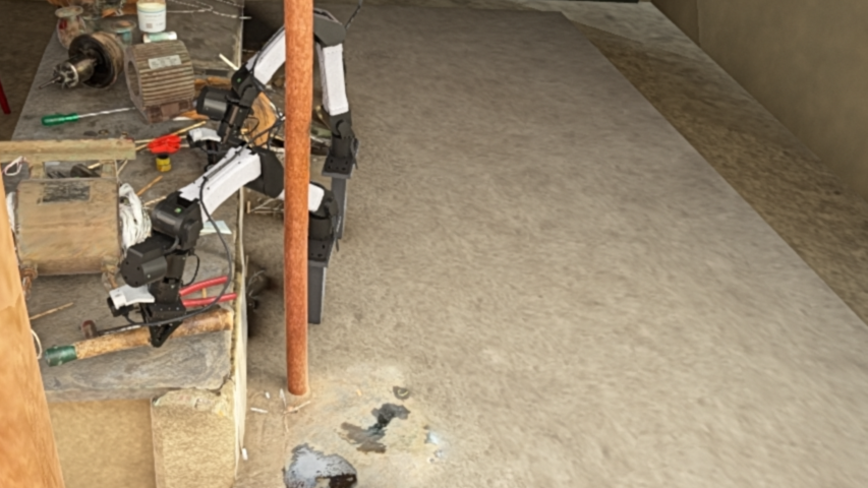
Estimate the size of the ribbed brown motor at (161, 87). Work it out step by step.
True size ≈ 27.3 cm
Edges: (151, 33), (168, 120)
Size in the image = √((168 − 151)² + (120 − 33)²) = 89 px
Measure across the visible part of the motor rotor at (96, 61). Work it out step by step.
True size ≈ 17.6 cm
Edges: (70, 43), (116, 76)
Size in the image = √((116 − 70)² + (76 − 43)²) = 57 px
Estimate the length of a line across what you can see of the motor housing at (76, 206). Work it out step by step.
True size ≈ 30.5 cm
Edges: (64, 139), (89, 273)
Size in the image = √((89 − 64)² + (273 − 139)²) = 136 px
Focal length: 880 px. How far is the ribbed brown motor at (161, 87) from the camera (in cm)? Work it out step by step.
Distance = focal length × true size ÷ size in the image = 880 × 27.3 ÷ 89 = 269.9 cm
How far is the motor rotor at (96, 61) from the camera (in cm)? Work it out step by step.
Distance = focal length × true size ÷ size in the image = 880 × 17.6 ÷ 57 = 271.7 cm
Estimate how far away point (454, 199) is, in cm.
282.4
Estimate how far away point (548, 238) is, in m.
2.658
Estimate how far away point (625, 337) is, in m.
2.265
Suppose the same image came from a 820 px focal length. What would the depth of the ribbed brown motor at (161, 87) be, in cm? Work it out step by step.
Distance = focal length × true size ÷ size in the image = 820 × 27.3 ÷ 89 = 251.5 cm
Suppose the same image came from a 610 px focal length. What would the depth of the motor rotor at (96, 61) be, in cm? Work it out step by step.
Distance = focal length × true size ÷ size in the image = 610 × 17.6 ÷ 57 = 188.4 cm
